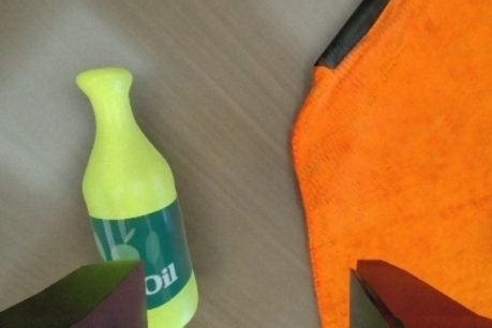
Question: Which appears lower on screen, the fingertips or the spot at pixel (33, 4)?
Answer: the fingertips

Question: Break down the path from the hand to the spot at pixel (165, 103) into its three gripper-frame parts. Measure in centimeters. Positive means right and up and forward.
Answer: [-4.0, +4.6, +6.4]

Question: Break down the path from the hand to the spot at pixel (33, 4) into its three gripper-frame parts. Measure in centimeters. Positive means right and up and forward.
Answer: [-8.5, +8.4, +5.5]

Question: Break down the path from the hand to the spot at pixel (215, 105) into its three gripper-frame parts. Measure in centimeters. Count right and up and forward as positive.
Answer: [-1.9, +4.5, +6.7]

